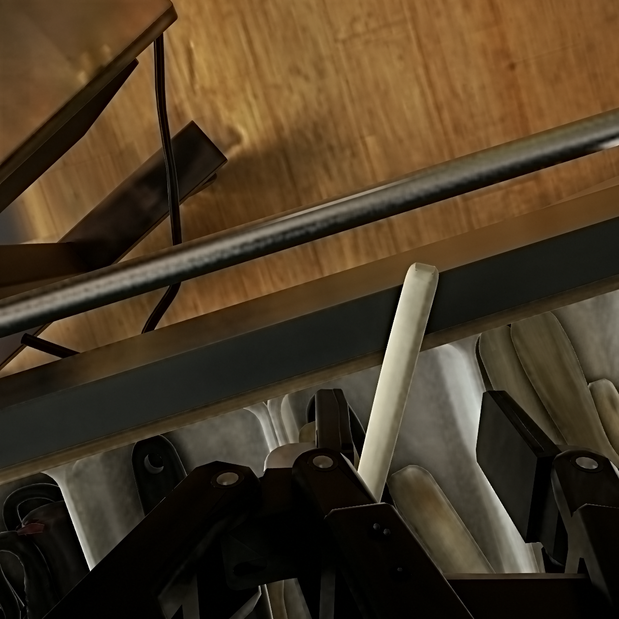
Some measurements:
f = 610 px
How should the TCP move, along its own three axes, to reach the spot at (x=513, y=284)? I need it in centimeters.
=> 4.2 cm right, 2.8 cm up, 4.3 cm forward
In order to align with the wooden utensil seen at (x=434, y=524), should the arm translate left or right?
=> Right
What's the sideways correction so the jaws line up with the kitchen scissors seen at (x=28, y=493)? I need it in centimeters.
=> 16.2 cm left
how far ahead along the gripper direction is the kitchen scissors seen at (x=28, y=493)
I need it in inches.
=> Around 4.5 in
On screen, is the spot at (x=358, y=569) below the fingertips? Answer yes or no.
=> Yes
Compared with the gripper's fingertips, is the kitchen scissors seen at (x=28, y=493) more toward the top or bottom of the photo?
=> Bottom
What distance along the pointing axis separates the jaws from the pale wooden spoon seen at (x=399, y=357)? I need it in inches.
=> Around 1.1 in
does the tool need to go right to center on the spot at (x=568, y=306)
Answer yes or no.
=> Yes
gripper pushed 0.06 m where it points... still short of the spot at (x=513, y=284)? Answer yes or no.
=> No
